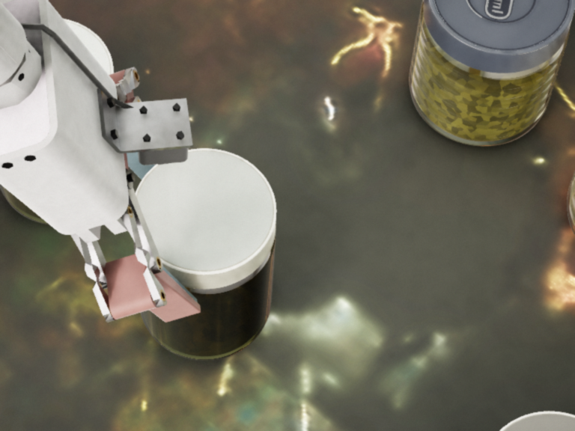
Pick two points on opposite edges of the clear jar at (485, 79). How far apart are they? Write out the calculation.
Physical span ≈ 8.8 cm
Endpoints: (411, 65), (551, 93)
Span in the image = √((551 - 411)² + (93 - 65)²) = 143 px
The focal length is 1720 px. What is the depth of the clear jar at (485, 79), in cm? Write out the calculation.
Depth = focal length · physical span / span in the image = 1720 · 8.8 / 143 = 105.8 cm
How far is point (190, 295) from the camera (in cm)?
90.4
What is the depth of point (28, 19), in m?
0.783
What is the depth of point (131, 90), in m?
0.904
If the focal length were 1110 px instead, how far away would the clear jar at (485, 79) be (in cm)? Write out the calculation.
Depth = focal length · physical span / span in the image = 1110 · 8.8 / 143 = 68.3 cm
